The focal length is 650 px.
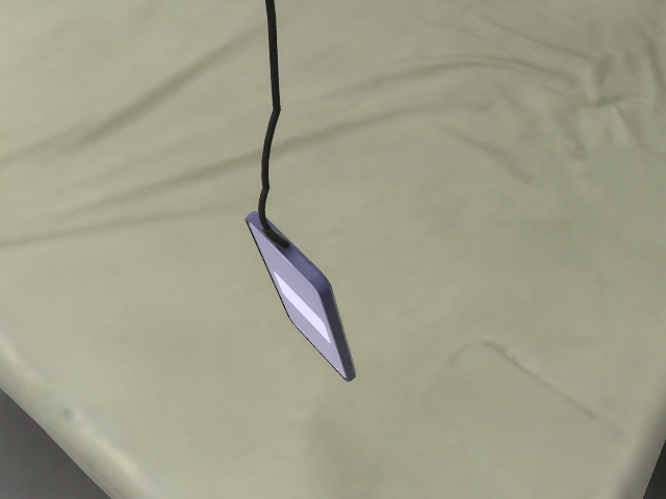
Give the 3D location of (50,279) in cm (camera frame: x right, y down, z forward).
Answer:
(-31.2, 3.3, 71.4)

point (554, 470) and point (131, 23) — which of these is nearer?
point (554, 470)

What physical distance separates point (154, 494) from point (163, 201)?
348 millimetres

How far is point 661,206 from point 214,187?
55.2 cm

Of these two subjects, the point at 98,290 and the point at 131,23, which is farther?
the point at 131,23

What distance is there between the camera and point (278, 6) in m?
1.034

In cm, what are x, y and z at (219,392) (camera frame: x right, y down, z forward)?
(-11.2, 14.1, 63.5)

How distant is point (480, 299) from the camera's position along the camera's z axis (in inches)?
27.74

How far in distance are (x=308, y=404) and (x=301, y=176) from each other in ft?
1.002

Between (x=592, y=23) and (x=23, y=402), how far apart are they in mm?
963

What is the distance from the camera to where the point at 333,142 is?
2.785 feet

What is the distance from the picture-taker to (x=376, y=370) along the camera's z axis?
25.66 inches

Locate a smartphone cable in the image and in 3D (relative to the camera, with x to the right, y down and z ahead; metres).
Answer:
(269, 230), at (-0.038, -0.011, 0.386)

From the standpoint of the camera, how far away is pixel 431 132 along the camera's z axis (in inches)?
34.03

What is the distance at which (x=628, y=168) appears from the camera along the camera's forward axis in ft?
2.735

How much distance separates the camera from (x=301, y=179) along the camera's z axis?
31.85 inches

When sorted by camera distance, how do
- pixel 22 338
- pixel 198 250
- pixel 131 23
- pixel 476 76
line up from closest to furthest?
pixel 22 338 < pixel 198 250 < pixel 476 76 < pixel 131 23

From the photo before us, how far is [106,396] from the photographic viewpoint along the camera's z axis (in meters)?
0.631
